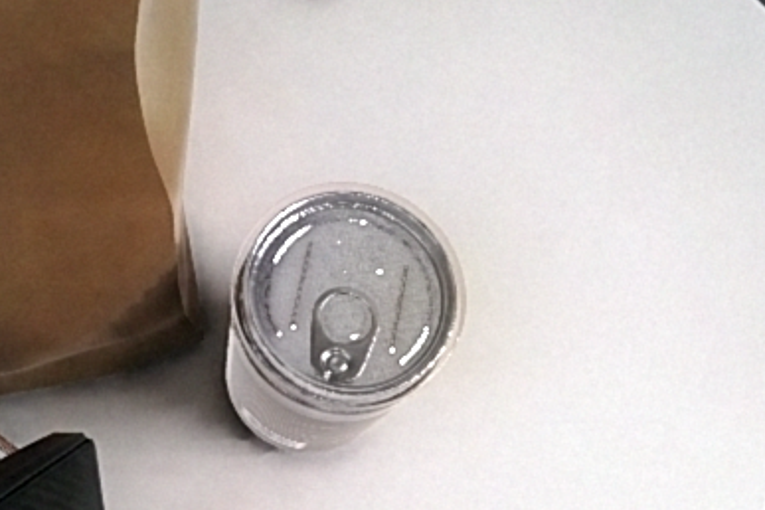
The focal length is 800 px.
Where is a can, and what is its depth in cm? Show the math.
Location: (327, 350)
Edge pixels: (231, 317), (464, 317)
Span in pixels = 464 - 231 = 233 px
Real span ≈ 7.1 cm
Depth = focal length * real span / span in pixels = 800 * 7.1 / 233 = 24.4 cm
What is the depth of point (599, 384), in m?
0.397
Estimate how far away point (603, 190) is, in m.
0.426
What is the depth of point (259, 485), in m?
0.342
